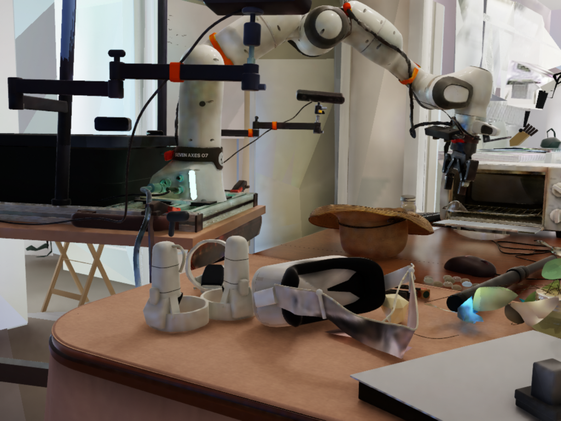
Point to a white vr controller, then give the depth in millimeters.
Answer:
(169, 308), 815 millimeters

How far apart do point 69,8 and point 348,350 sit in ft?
3.159

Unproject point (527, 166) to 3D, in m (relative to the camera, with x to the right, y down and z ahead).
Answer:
(0.716, -0.126, 1.650)

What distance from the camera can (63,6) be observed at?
1243 mm

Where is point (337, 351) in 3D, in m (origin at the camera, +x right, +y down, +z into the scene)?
(0.075, 0.186, 0.753)

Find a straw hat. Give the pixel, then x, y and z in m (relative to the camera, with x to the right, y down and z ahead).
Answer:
(359, 226), at (0.179, 0.037, 1.299)

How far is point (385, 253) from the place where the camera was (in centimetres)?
131.5

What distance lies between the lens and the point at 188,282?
3.602 ft

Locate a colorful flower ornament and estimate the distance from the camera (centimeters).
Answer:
(544, 307), 78.4 centimeters

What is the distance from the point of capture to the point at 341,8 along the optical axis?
1436mm

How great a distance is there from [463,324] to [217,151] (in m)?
0.795

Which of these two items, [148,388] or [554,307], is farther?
[554,307]

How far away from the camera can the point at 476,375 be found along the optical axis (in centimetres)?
61.7

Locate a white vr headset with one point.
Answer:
(360, 291)

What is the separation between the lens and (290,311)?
0.752m

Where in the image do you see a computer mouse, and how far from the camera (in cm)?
[469,267], 117.7 cm

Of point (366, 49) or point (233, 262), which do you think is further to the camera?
point (366, 49)

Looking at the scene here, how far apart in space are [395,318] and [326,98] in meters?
1.312

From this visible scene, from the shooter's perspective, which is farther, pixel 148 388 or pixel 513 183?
pixel 513 183

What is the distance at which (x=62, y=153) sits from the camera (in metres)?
1.288

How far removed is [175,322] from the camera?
811mm

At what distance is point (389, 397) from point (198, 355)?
0.870ft
